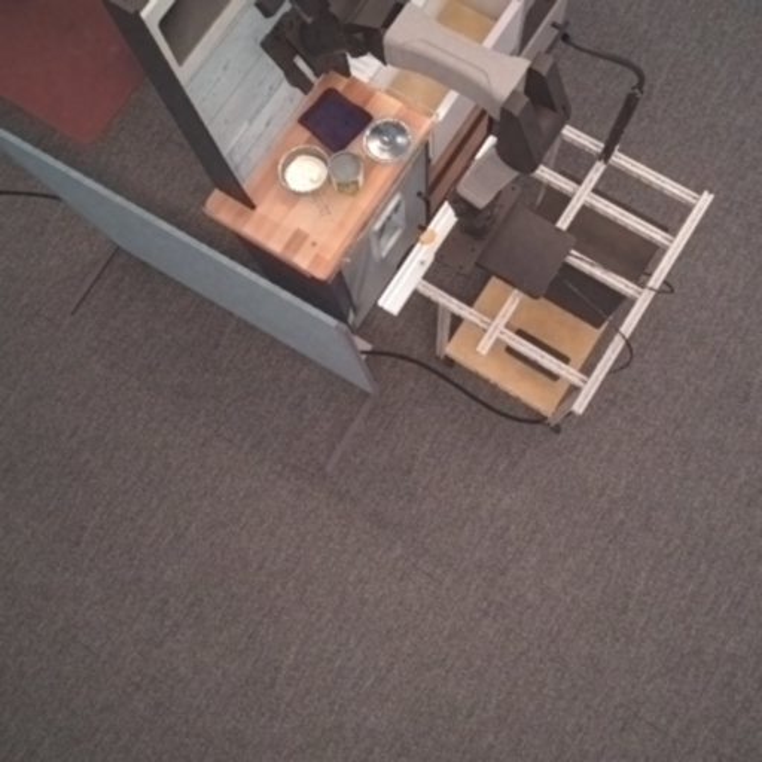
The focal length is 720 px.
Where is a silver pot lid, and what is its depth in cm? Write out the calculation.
Position in the image: (389, 139)
Edges: (363, 139), (412, 139)
Span in pixels = 412 - 363 = 49 px
Actual span: about 9.5 cm
Distance from the camera = focal length * actual span / span in pixels = 720 * 9.5 / 49 = 139.6 cm
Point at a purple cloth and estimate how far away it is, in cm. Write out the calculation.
Position in the image: (328, 121)
Edges: (317, 139), (351, 101)
Span in pixels = sqrt((351 - 317)^2 + (139 - 101)^2) = 51 px
Actual span: about 10.1 cm
Distance from the camera = focal length * actual span / span in pixels = 720 * 10.1 / 51 = 142.6 cm
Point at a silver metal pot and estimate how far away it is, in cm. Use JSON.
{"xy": [310, 173], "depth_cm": 138.8}
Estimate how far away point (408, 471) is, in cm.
178.4
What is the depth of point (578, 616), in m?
1.690
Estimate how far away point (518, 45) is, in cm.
164.6
